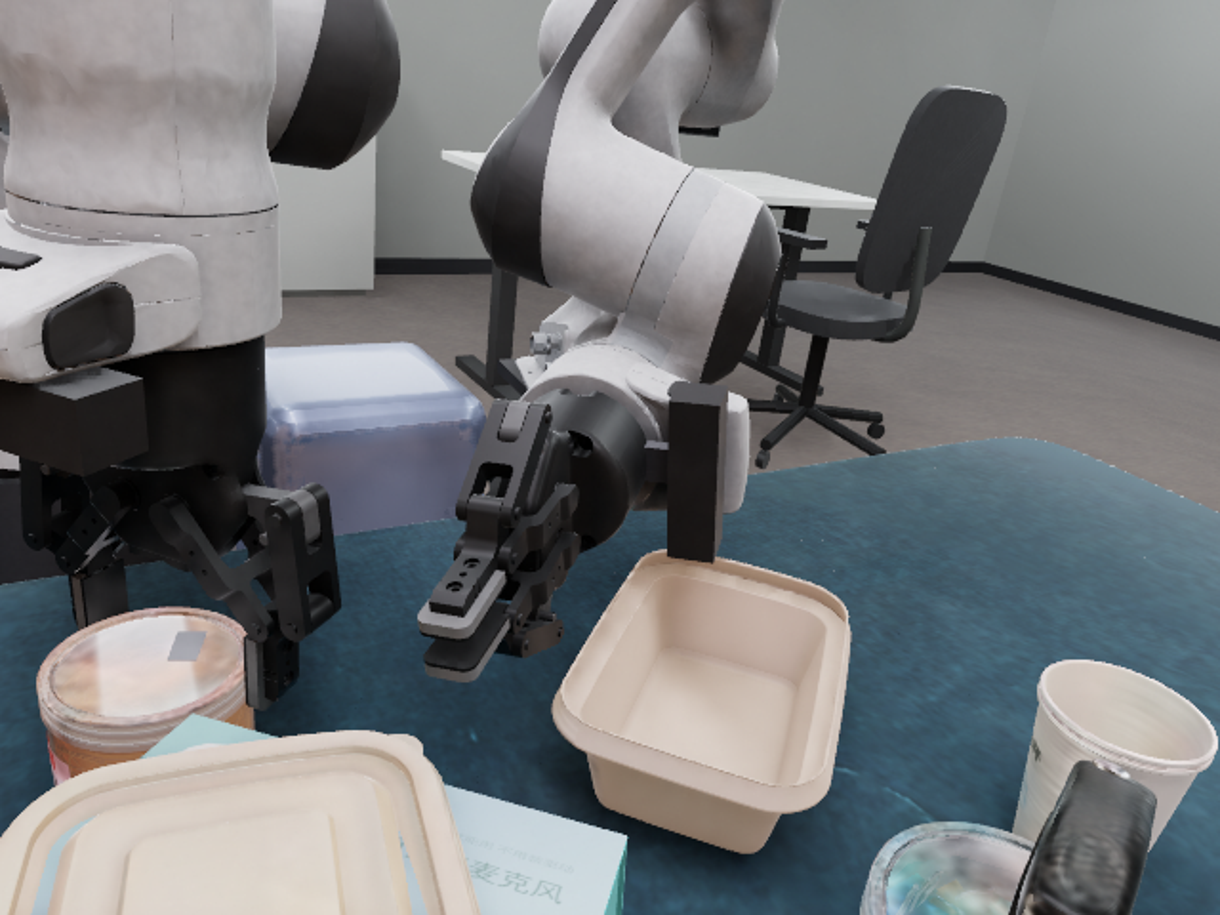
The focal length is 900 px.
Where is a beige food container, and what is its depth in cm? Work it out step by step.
Position in the image: (711, 753)
Edge pixels: (579, 652), (838, 739)
Size in the image = √((838 − 579)² + (739 − 652)²) = 273 px
Actual size ≈ 13.2 cm
Distance from the camera = focal length × actual size ÷ size in the image = 900 × 13.2 ÷ 273 = 43.5 cm
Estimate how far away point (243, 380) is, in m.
0.341
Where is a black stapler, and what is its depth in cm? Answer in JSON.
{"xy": [1098, 793], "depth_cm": 30.6}
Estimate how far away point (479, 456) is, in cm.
37.6
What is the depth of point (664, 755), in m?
0.380
